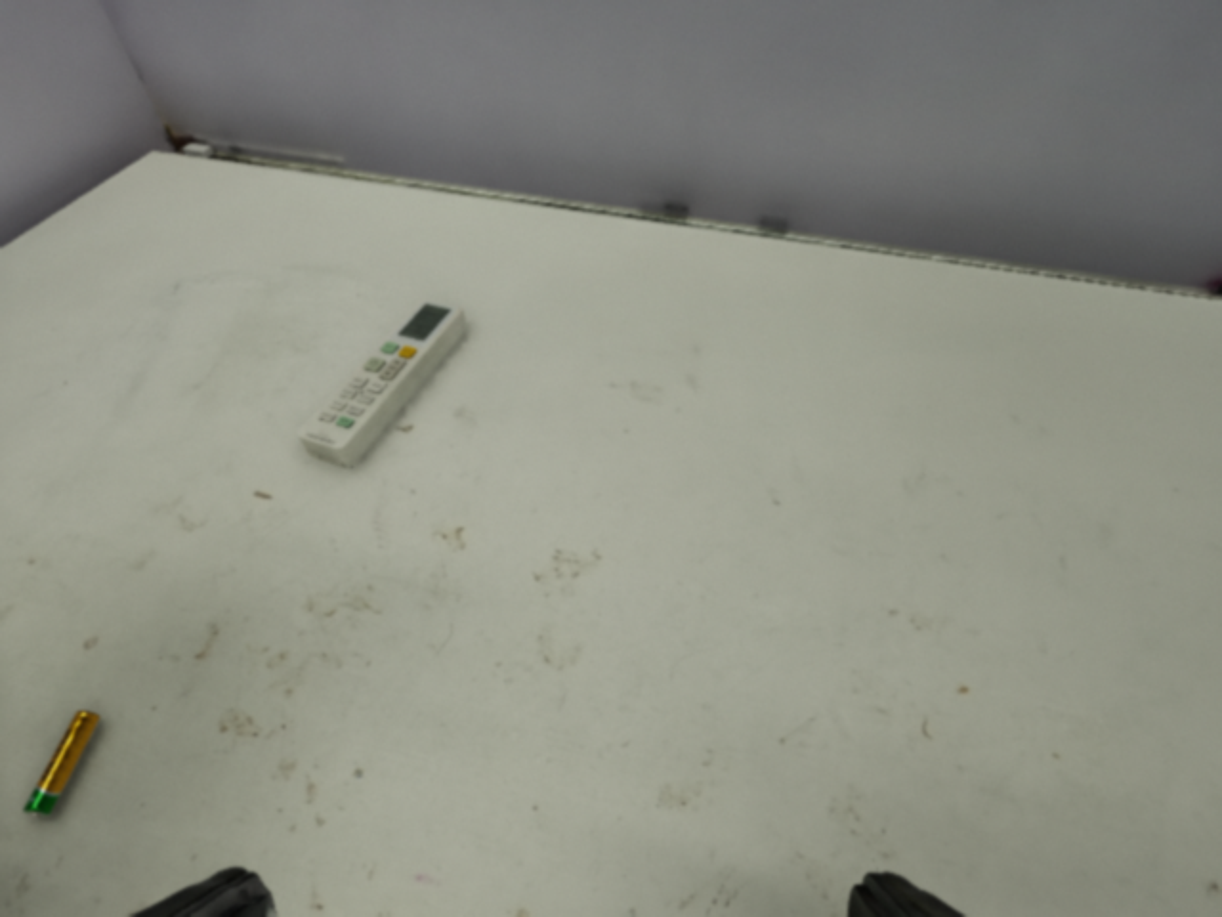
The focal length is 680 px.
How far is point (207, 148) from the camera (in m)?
0.735
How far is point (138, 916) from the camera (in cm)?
8.9
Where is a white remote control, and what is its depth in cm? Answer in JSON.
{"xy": [434, 323], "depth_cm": 48.2}
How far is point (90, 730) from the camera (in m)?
0.315
